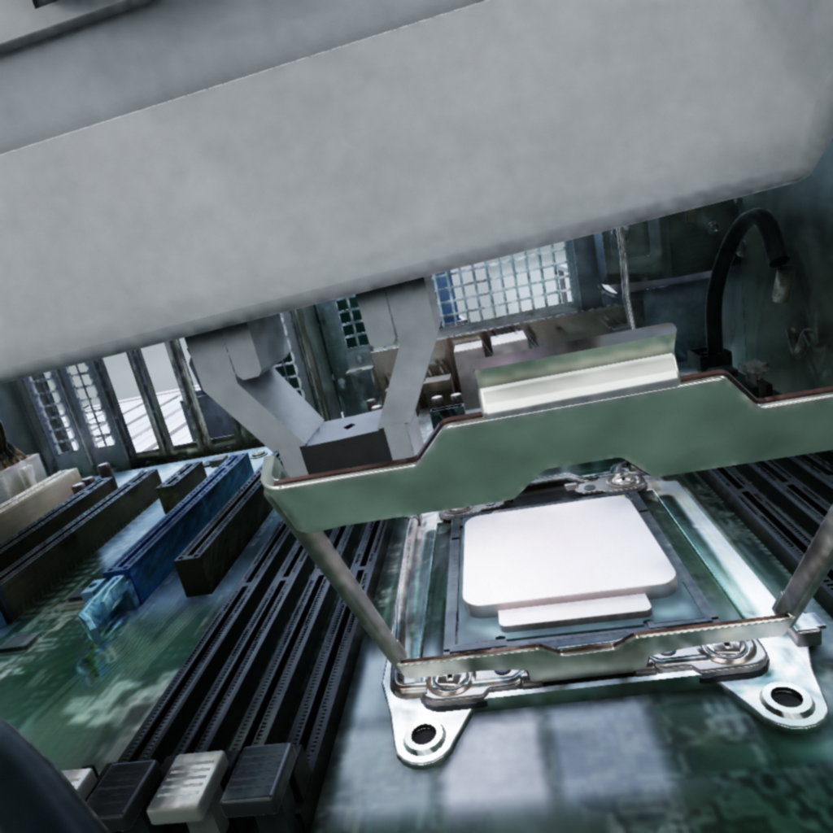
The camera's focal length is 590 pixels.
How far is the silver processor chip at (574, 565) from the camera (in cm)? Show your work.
Actual size ~ 4.3 cm
Edge pixels: (460, 578), (667, 556)
Apparent size = sqrt((667 - 460)**2 + (578 - 556)**2) = 208 px
Depth = focal length * actual size / apparent size = 590 * 4.3 / 208 = 12.2 cm
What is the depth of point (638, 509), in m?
0.150
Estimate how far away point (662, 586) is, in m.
0.114
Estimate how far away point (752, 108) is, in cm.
9.4
